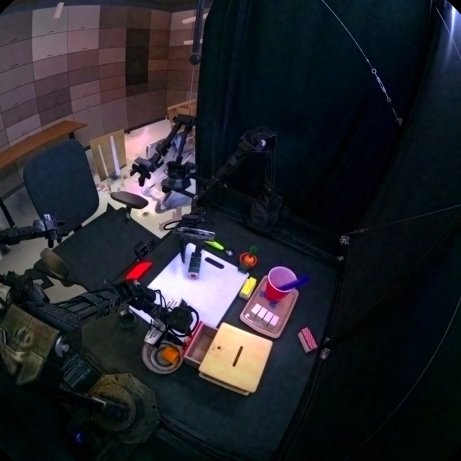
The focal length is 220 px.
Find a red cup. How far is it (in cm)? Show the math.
Location: (275, 277)
Edge pixels: (265, 297), (291, 270)
Span in pixels = √((291 - 265)² + (297 - 270)²) = 37 px
Physical span ≈ 13.0 cm
Distance from the camera = focal length × physical span / span in pixels = 220 × 13.0 / 37 = 77.3 cm
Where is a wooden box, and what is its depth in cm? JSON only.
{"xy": [233, 356], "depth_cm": 48.5}
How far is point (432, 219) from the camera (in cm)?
31.8
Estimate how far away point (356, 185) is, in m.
0.834
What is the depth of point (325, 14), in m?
0.475
